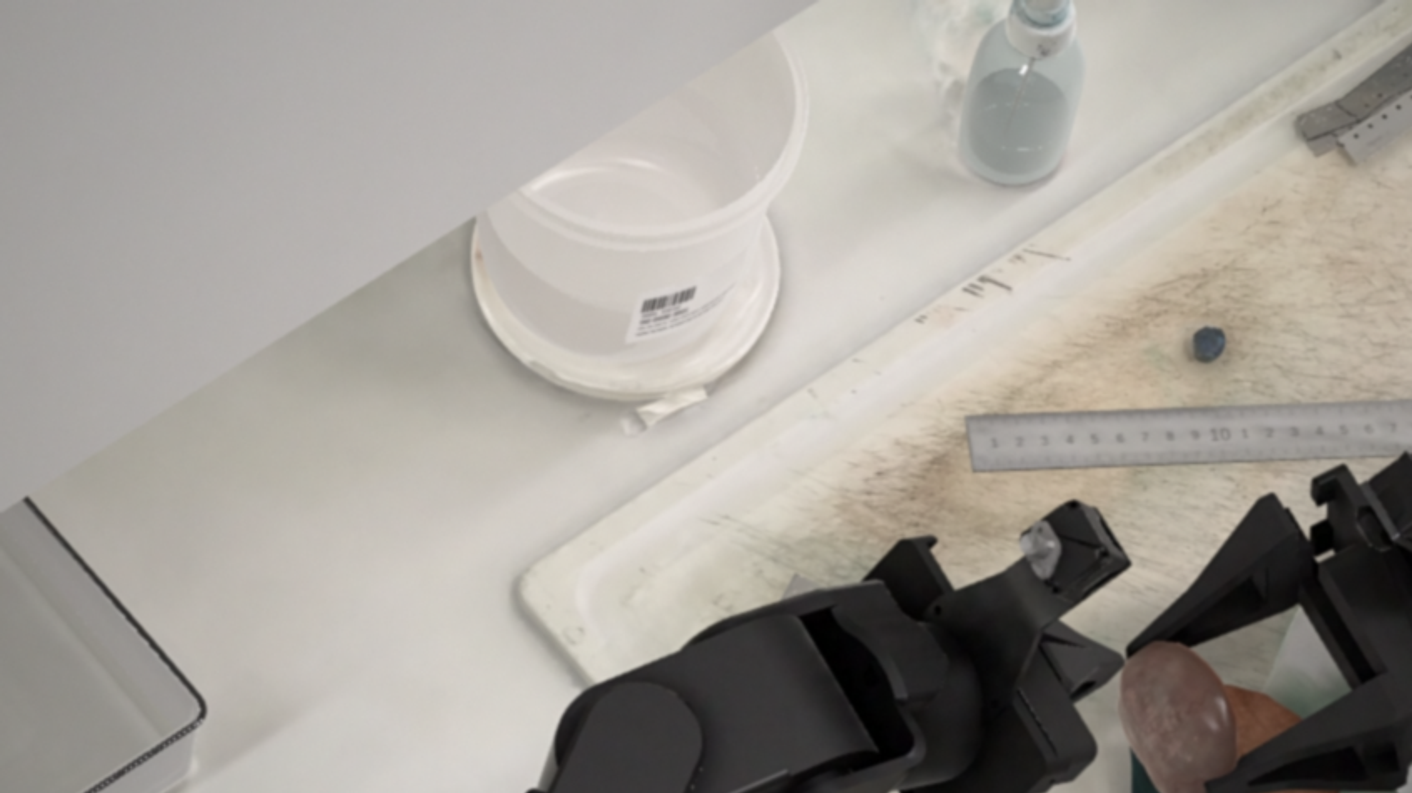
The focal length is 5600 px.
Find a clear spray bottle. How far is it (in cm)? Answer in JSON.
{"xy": [996, 141], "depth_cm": 221.5}
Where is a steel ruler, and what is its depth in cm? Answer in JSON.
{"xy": [1038, 434], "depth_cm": 218.0}
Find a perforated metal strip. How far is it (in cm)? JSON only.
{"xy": [1404, 107], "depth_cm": 227.2}
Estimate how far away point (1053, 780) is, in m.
1.948
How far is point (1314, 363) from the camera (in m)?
2.213
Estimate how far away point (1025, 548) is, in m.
1.897
